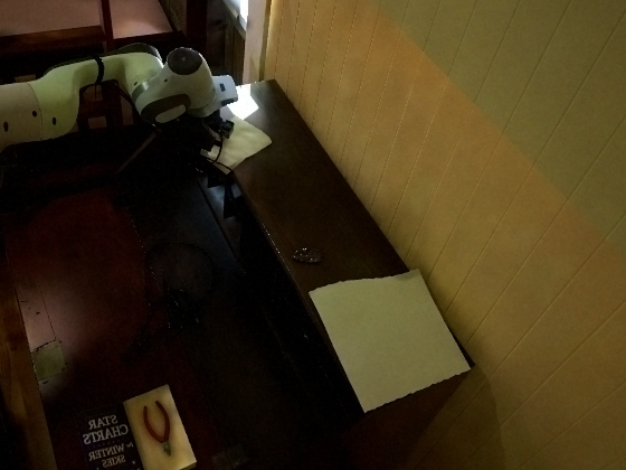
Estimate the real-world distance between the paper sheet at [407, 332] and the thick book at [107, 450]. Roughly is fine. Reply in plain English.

Measured point to point, the paper sheet at [407, 332] and the thick book at [107, 450] are 67 cm apart.

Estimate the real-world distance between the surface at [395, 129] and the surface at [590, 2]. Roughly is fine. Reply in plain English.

Measured point to point, the surface at [395, 129] and the surface at [590, 2] are 55 cm apart.

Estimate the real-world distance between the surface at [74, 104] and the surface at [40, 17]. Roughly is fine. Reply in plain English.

Measured point to point, the surface at [74, 104] and the surface at [40, 17] are 128 cm apart.

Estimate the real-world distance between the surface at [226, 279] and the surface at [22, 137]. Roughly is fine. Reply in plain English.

Measured point to point, the surface at [226, 279] and the surface at [22, 137] are 67 cm apart.

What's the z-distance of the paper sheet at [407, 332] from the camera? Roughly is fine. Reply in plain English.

The z-distance from the camera to the paper sheet at [407, 332] is 128 cm.

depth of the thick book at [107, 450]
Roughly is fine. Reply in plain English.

Seen from the camera, the thick book at [107, 450] lies at a depth of 124 cm.

